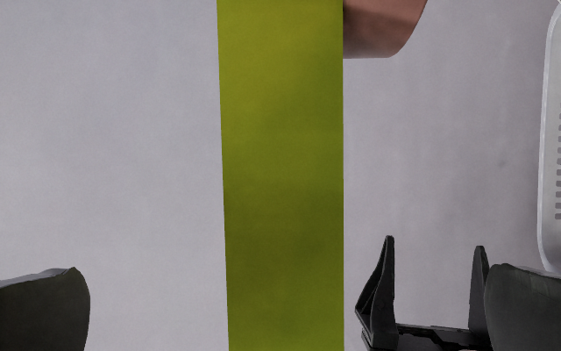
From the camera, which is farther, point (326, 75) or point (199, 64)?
point (199, 64)

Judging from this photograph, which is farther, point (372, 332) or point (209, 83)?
point (209, 83)

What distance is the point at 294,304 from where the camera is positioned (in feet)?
0.403

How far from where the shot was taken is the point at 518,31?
71.9 centimetres

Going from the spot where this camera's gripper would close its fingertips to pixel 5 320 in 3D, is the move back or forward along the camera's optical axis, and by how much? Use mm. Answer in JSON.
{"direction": "back", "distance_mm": 30}

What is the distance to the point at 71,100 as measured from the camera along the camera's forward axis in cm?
72.6

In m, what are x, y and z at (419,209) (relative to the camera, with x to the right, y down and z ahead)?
(0.160, 0.039, 0.748)

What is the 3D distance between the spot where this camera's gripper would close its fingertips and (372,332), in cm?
42.6

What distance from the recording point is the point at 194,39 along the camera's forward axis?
0.717m

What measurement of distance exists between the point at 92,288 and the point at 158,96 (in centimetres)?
23.8

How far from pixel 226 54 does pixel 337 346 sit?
5.8cm

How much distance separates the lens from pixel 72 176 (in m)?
0.739

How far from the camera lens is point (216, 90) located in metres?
0.725

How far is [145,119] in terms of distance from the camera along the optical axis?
73.0cm

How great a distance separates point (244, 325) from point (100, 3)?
0.654 metres

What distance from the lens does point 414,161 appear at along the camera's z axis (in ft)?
2.426

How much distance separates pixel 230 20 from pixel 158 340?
70.5cm

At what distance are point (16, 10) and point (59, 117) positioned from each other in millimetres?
124

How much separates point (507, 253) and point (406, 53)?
0.855 ft

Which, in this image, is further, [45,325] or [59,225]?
[59,225]

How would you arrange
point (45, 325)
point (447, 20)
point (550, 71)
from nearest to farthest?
point (45, 325) → point (550, 71) → point (447, 20)

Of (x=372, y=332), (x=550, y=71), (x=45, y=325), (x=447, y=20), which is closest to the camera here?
(x=45, y=325)

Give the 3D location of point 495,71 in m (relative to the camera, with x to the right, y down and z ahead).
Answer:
(0.240, -0.116, 0.725)

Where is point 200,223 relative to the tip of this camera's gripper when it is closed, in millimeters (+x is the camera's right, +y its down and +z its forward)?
(-94, 41, 624)

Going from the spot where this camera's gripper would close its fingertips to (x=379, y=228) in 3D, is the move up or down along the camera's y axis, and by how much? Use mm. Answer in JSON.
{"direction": "down", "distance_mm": 48}

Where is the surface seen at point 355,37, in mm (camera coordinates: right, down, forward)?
(15, -27, 128)

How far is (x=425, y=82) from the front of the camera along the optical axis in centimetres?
72.6
